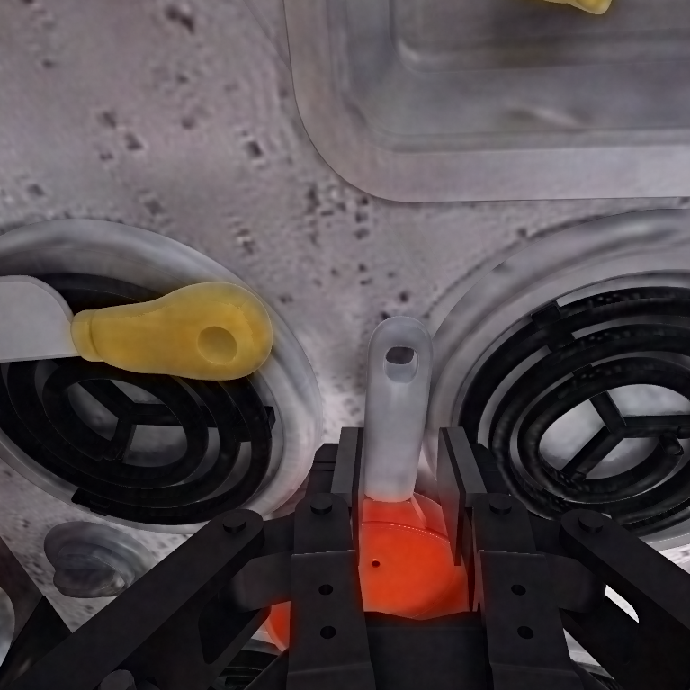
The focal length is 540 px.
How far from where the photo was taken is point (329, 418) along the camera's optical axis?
0.649ft

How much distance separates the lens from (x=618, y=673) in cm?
10.1

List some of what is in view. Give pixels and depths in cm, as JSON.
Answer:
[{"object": "stove knob", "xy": [101, 575], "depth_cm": 25.2}]

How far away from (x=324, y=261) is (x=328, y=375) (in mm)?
42

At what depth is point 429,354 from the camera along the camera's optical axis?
0.151 metres

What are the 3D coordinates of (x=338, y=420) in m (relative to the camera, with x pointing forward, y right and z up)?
(0.198, -0.002, -0.028)

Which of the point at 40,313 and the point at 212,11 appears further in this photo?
the point at 40,313

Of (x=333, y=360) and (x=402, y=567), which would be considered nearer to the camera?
(x=333, y=360)

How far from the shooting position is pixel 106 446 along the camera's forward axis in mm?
199

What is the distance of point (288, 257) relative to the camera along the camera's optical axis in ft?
0.542

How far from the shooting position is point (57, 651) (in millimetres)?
87

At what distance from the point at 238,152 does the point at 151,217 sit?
0.035m

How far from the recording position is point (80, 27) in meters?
0.140

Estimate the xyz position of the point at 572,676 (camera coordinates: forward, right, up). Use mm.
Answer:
(71, 32, -46)

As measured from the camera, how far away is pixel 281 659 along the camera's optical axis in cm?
8.6

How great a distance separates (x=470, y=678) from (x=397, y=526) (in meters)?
0.106

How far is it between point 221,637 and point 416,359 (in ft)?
0.273

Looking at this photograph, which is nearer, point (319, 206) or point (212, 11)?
point (212, 11)
